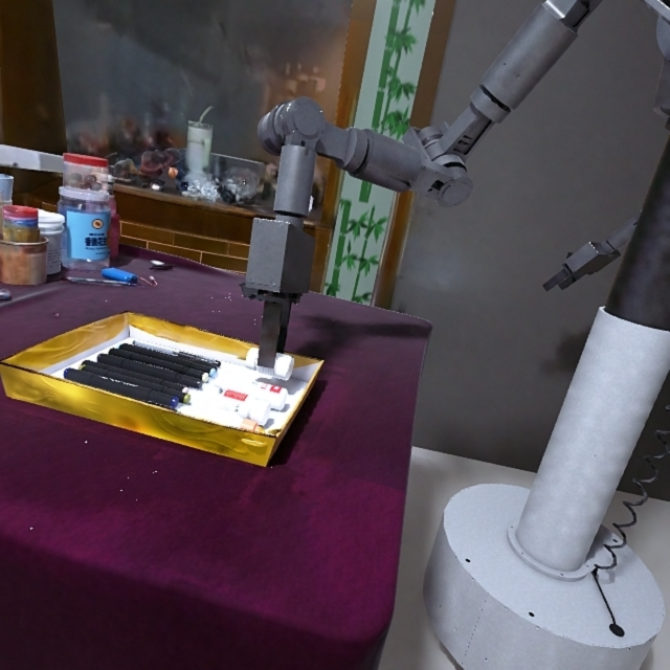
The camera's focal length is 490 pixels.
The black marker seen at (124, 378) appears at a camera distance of 61.0cm.
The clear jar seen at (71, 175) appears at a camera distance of 98.5cm.
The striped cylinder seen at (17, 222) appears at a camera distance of 86.2cm.
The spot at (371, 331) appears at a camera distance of 102.7cm.
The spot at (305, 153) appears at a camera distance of 63.5cm.
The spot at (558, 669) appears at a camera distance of 98.1cm.
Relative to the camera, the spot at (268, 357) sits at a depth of 64.7cm.
